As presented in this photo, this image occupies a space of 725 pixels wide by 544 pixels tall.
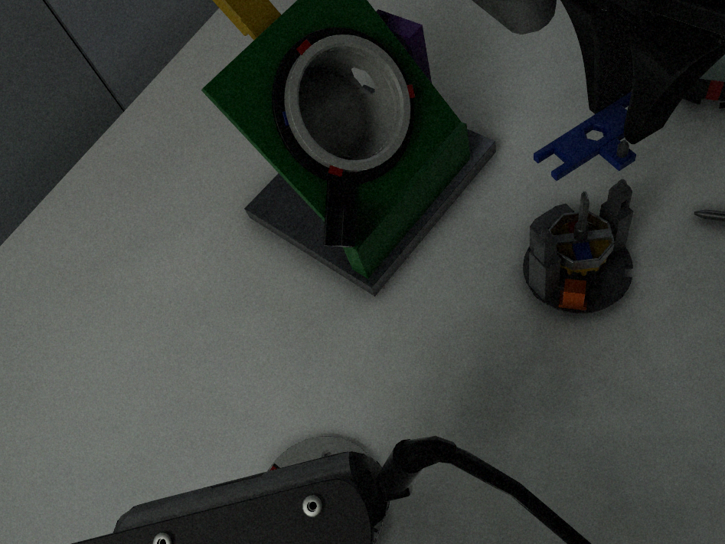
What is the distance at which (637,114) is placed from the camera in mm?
294

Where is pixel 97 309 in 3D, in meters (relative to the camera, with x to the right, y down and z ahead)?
(-0.195, 0.027, 0.474)

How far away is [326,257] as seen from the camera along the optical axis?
1.434 feet

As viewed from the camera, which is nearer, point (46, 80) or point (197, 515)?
point (197, 515)

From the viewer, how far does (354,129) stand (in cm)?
43.3

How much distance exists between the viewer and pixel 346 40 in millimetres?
377

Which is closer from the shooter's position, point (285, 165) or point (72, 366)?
point (285, 165)

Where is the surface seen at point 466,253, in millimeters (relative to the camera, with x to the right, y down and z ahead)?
(70, -13, 431)

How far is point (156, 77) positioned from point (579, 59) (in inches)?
14.71

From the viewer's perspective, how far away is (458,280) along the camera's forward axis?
0.42m

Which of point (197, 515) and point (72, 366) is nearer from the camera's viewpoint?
point (197, 515)

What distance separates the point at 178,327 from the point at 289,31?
0.21m

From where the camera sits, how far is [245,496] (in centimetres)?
18.7

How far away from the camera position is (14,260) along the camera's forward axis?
51.8 cm

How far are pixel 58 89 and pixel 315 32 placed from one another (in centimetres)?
38.2

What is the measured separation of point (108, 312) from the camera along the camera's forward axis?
470mm

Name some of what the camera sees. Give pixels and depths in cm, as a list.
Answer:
- blue h-shaped plate [605,119]: 32.1 cm
- stand [435,142]: 41.8 cm
- rotor [574,247]: 37.7 cm
- case [357,120]: 43.4 cm

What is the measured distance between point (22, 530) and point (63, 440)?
57 millimetres
